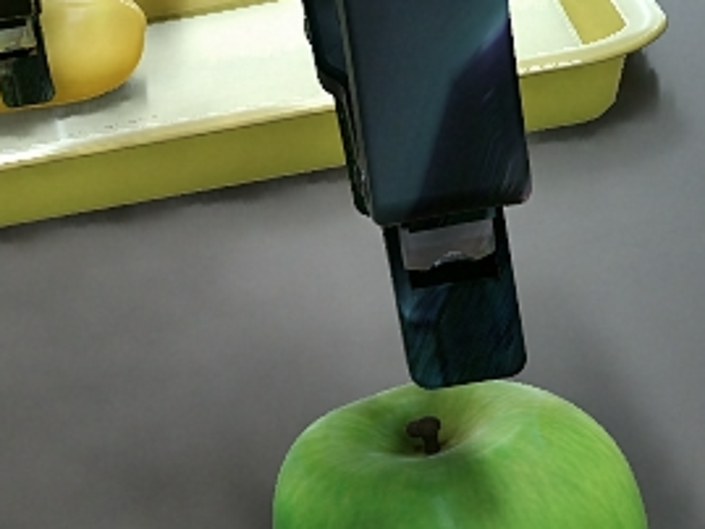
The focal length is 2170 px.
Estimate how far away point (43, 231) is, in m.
0.808
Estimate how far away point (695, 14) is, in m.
0.877
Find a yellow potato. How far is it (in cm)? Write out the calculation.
Pixel: (98, 19)
Endpoints: (44, 44), (141, 54)
Span in pixels = √((141 − 44)² + (54 − 44)²) = 98 px
Actual span ≈ 4.1 cm
Depth = focal length × actual span / span in pixels = 2170 × 4.1 / 98 = 90.8 cm
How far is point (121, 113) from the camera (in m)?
0.901
